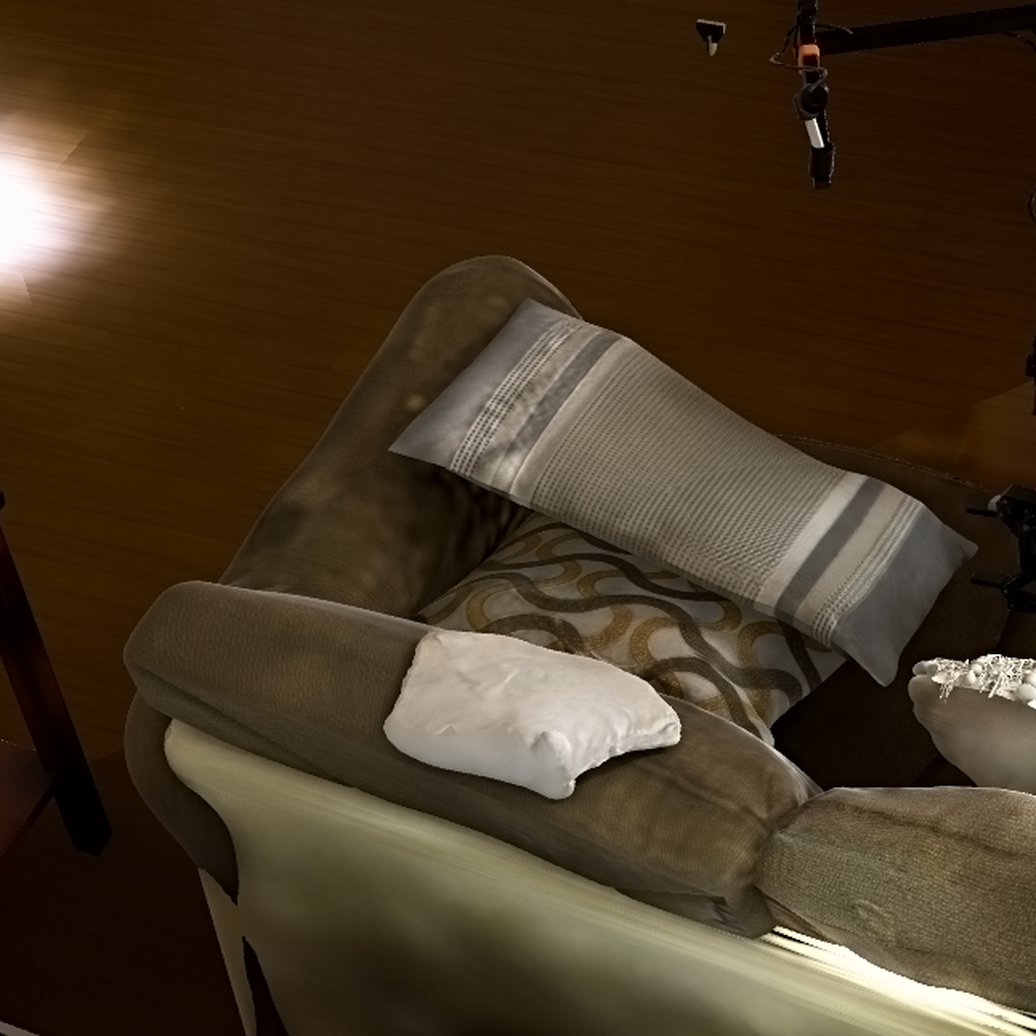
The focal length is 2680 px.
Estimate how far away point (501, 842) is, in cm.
265.8
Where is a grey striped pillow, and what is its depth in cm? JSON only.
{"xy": [658, 435], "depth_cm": 299.5}
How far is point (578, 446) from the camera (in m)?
2.971
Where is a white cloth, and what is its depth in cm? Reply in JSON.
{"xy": [520, 722], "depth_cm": 254.9}
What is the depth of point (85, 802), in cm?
363.4
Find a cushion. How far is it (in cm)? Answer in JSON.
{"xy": [265, 672], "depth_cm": 268.6}
